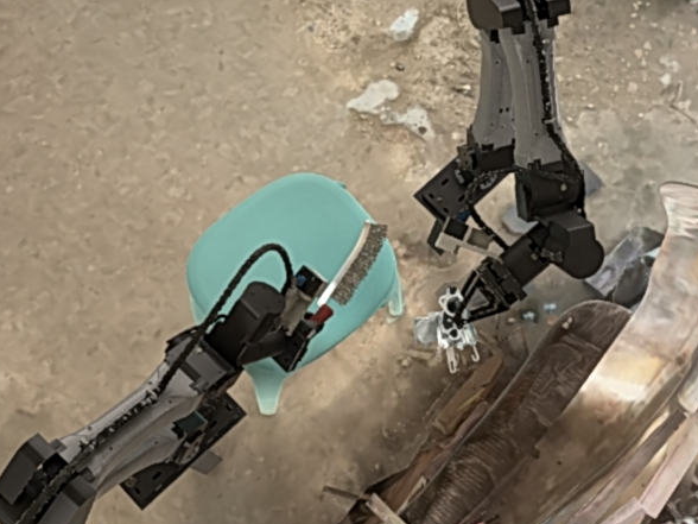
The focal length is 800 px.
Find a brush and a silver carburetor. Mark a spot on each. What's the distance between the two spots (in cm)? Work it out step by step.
Brush: pixel (332, 290), depth ≈ 122.0 cm
Silver carburetor: pixel (425, 332), depth ≈ 111.7 cm
Offset across the image ≈ 14.7 cm
Depth offset = 122.0 - 111.7 = 10.3 cm
Total distance = sqrt(offset across the image^2 + depth offset^2) = sqrt(14.7^2 + 10.3^2) = 17.9 cm
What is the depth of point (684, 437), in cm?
91.8
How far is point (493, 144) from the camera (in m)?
1.206
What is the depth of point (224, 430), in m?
1.232
